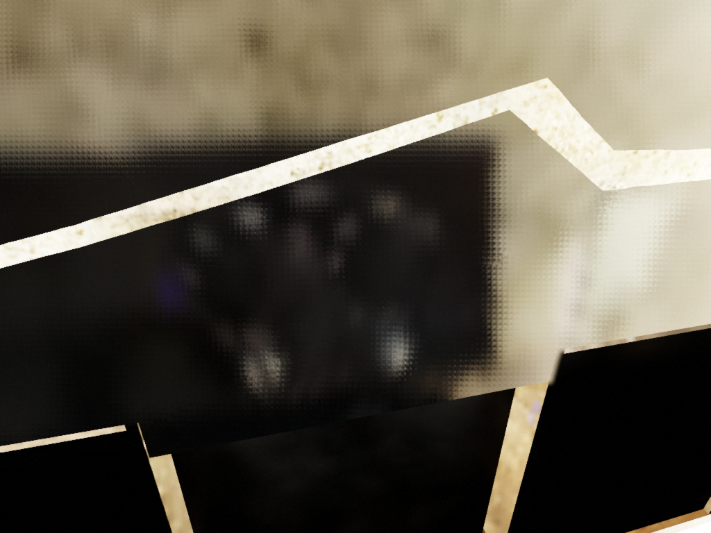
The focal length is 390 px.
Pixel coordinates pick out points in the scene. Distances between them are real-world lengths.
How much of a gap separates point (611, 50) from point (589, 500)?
1.116m

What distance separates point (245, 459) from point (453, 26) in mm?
837

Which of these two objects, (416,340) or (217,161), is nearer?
(217,161)

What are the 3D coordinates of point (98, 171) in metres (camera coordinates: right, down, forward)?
(-0.300, -0.110, 0.458)

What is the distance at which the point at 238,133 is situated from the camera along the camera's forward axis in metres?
0.477

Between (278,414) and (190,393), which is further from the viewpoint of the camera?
(278,414)

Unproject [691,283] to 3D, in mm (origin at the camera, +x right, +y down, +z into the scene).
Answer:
(682, 35, 798)

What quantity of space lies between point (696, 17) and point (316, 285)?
66.5 cm

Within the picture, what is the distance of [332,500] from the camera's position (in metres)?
0.925

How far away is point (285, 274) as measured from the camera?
1.871 feet

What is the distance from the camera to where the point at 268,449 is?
80.6 centimetres

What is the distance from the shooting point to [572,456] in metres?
0.961

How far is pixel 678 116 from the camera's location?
62.1 centimetres

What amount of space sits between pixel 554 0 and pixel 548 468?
0.976 metres

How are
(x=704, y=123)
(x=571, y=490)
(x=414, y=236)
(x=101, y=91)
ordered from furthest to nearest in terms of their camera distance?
(x=571, y=490)
(x=704, y=123)
(x=414, y=236)
(x=101, y=91)

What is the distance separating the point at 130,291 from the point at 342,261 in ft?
0.953

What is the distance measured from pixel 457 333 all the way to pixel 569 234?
0.836 feet

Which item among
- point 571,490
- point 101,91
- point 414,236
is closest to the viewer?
point 101,91

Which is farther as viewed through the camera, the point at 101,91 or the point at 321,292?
the point at 321,292

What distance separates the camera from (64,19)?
0.395 metres

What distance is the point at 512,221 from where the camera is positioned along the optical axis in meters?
0.628

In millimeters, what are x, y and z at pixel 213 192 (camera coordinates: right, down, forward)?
(-187, -98, 518)

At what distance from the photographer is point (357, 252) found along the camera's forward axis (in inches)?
23.01
